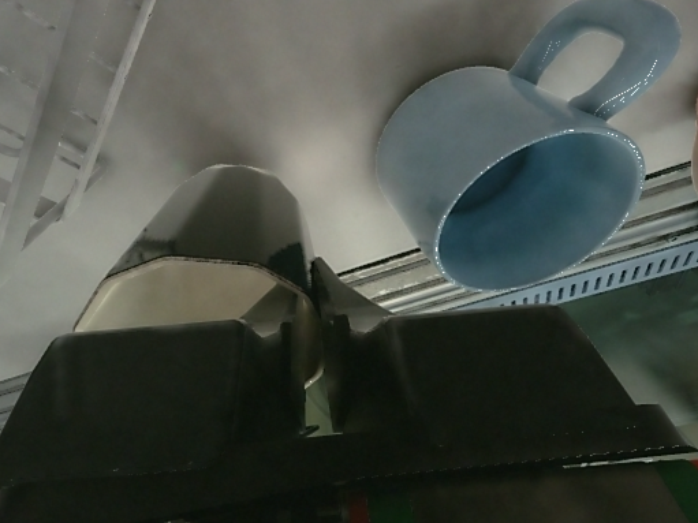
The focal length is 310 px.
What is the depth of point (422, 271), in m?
0.275
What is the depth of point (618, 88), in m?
0.116
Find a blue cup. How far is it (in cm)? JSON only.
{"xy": [480, 133], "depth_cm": 12.9}
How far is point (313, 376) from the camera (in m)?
0.120
